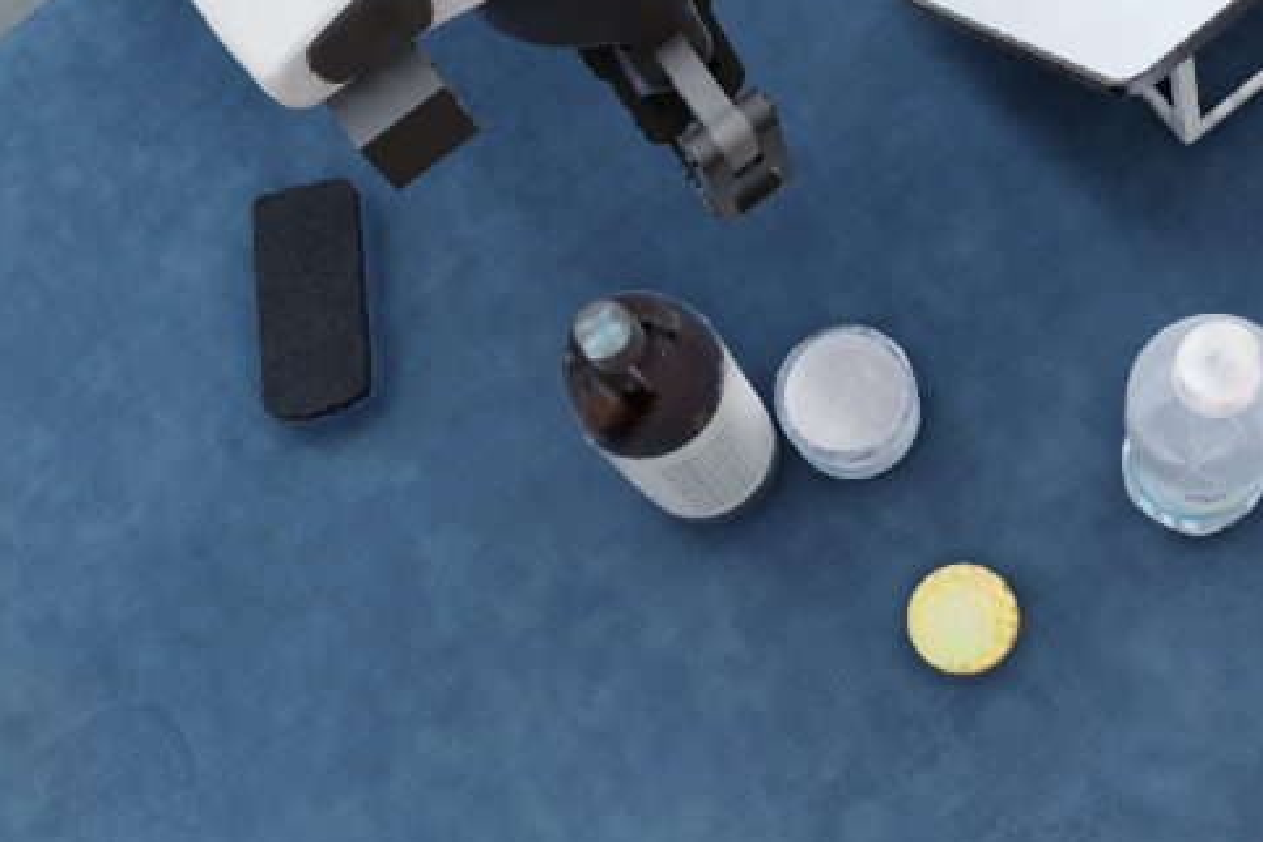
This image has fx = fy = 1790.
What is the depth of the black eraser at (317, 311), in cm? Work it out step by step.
True size ≈ 11.8 cm
Endpoints: (310, 183), (325, 428)
Size in the image = sqrt((325 - 310)^2 + (428 - 183)^2) = 245 px
Depth = focal length * true size / size in the image = 1790 * 11.8 / 245 = 86.2 cm
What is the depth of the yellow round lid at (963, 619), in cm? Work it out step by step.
True size ≈ 4.9 cm
Endpoints: (907, 619), (1019, 619)
Size in the image = 1019 - 907 = 112 px
Depth = focal length * true size / size in the image = 1790 * 4.9 / 112 = 78.3 cm
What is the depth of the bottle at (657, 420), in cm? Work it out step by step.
True size ≈ 6.5 cm
Endpoints: (613, 465), (728, 350)
Size in the image = sqrt((728 - 613)^2 + (465 - 350)^2) = 163 px
Depth = focal length * true size / size in the image = 1790 * 6.5 / 163 = 71.4 cm
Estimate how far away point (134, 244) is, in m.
0.89
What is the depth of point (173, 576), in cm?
85.5
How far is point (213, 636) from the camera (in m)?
0.85
